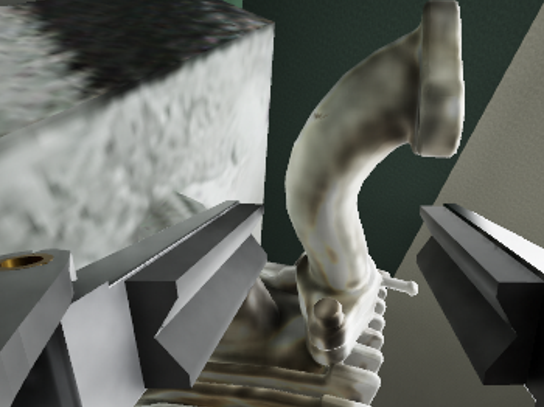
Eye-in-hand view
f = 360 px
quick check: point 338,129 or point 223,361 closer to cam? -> Point 338,129.
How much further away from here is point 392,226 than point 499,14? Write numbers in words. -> Three hundred ninety-three millimetres.
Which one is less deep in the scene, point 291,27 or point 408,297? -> Point 291,27.
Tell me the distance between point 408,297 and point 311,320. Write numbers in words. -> One thousand one hundred seventy-eight millimetres.
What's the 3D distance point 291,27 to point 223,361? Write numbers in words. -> Eight hundred fifty-six millimetres.
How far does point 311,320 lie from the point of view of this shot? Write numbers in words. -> One hundred sixteen millimetres.
